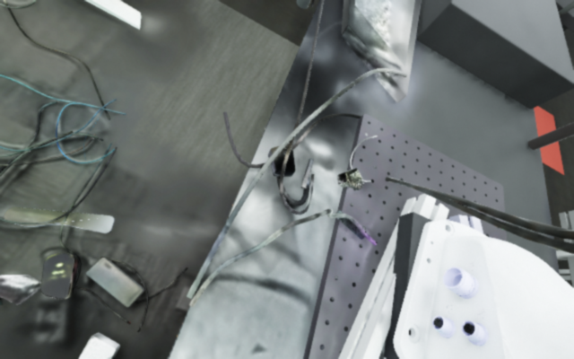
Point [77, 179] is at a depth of 90.1 cm.
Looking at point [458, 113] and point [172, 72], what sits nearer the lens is point [458, 113].
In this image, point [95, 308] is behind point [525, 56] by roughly 25.7 cm.
